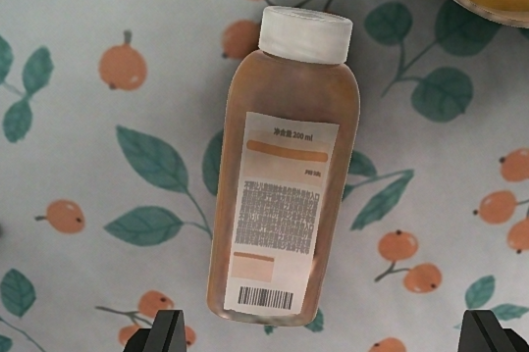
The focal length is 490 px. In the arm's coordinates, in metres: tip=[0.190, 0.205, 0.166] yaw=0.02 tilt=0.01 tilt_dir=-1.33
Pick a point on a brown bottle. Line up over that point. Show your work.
Brown bottle: pixel (281, 276)
Spot straight below the gripper: (308, 198)
Offset right in the picture: about -0.013 m
Offset up in the picture: about -0.045 m
Picture right, in the arm's axes = (cos(yaw), sin(yaw)) = (cos(0.02), sin(0.02)) = (1.000, 0.020)
Picture up, in the arm's axes = (-sin(yaw), cos(yaw)) = (-0.020, 1.000)
Move = offset right * picture right + offset up * picture up = -0.013 * (1.000, 0.020) + (-0.045) * (-0.020, 1.000) = (-0.012, -0.045) m
New position = tip + move = (0.190, 0.205) + (-0.012, -0.045) = (0.178, 0.160) m
Distance to move = sqrt((-0.012)^2 + (-0.045)^2) = 0.047 m
Lined up before moving (within 0.02 m)? 0.047 >= 0.02, so no
